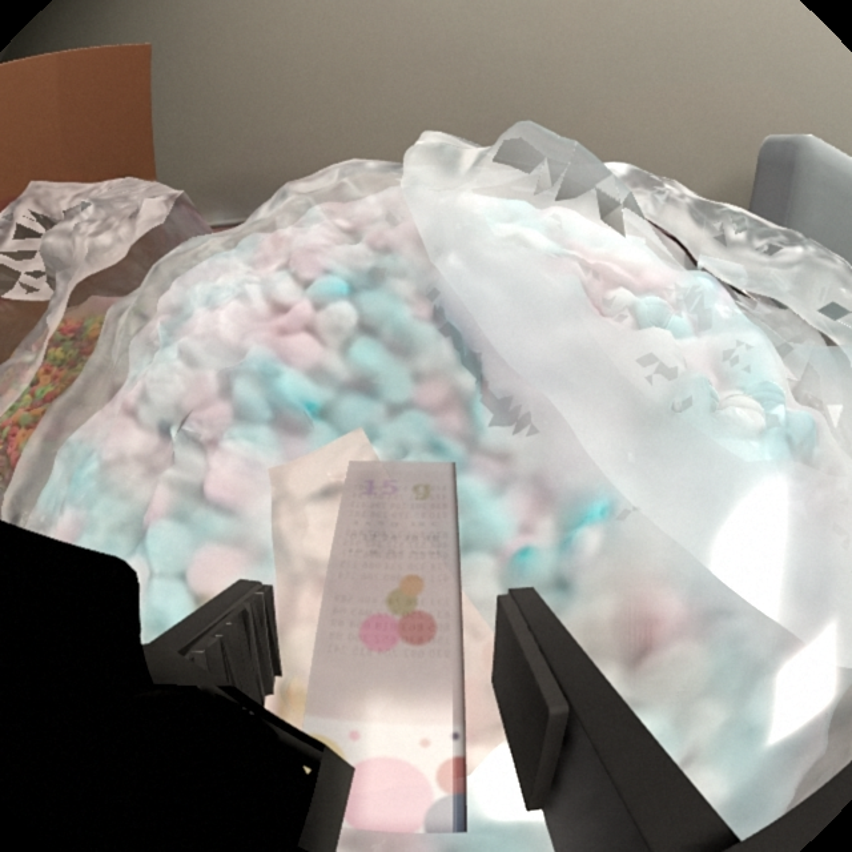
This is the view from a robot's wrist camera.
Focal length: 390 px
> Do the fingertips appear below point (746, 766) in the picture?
No.
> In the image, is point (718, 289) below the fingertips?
No.
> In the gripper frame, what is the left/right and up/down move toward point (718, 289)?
19.5 centimeters to the right; 14.2 centimeters up.
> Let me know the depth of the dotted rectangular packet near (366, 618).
11.0 centimeters.
